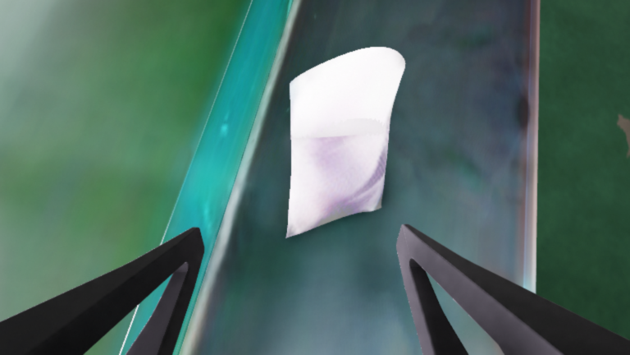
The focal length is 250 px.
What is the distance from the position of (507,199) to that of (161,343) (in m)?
0.302

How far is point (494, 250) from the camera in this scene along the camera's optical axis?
0.243m

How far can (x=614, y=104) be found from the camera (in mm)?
1156

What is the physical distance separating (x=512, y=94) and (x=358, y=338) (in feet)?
0.999

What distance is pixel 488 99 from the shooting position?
282 millimetres

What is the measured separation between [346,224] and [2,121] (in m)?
0.368

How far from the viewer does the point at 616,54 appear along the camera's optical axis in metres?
1.225

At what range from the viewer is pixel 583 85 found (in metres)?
1.175

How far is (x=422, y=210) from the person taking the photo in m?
0.249

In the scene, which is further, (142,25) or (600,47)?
(600,47)

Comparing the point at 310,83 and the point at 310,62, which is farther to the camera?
the point at 310,62

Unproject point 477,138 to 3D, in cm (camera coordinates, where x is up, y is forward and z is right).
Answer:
(4.2, 27.0, 17.4)

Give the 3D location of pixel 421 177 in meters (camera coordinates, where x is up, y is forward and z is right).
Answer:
(0.000, 0.257, 0.108)

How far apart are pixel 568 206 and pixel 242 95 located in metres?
1.366

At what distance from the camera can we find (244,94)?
0.880 ft

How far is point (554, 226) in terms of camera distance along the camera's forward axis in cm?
100.8

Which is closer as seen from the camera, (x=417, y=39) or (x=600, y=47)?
(x=417, y=39)
